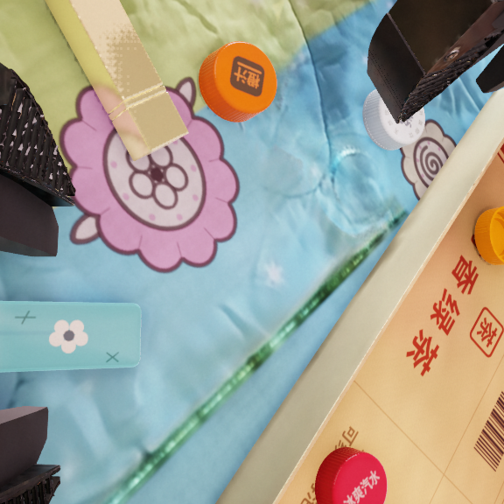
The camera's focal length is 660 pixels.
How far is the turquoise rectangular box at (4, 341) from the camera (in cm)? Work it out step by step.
Actual span ≈ 2.2 cm
Endpoints: (4, 301), (4, 371)
Span in the image = 371 - 301 = 70 px
Depth = focal length × actual span / span in the image = 660 × 2.2 / 70 = 20.7 cm
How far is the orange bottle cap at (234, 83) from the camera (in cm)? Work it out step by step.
Actual span ≈ 3.2 cm
Endpoints: (205, 102), (270, 61)
Span in the image = √((270 - 205)² + (102 - 61)²) = 77 px
Depth = focal length × actual span / span in the image = 660 × 3.2 / 77 = 27.4 cm
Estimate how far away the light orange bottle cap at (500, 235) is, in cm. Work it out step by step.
Actual span ≈ 3.1 cm
Endpoints: (500, 206), (500, 265)
Span in the image = 265 - 206 = 59 px
Depth = focal length × actual span / span in the image = 660 × 3.1 / 59 = 34.7 cm
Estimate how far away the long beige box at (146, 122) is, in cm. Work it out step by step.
Actual span ≈ 2.4 cm
Endpoints: (119, 137), (175, 107)
Span in the image = √((175 - 119)² + (137 - 107)²) = 64 px
Depth = focal length × actual span / span in the image = 660 × 2.4 / 64 = 24.8 cm
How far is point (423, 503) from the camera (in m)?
0.310
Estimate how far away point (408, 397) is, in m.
0.311
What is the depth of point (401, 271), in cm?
29.0
